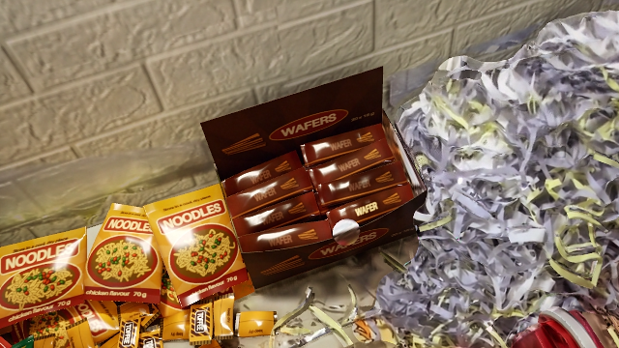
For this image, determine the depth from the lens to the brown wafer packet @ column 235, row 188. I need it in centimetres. 71.7
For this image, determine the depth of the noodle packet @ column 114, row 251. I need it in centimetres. 69.1
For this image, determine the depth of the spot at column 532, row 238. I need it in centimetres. 62.4
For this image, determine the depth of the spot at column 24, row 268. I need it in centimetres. 67.6
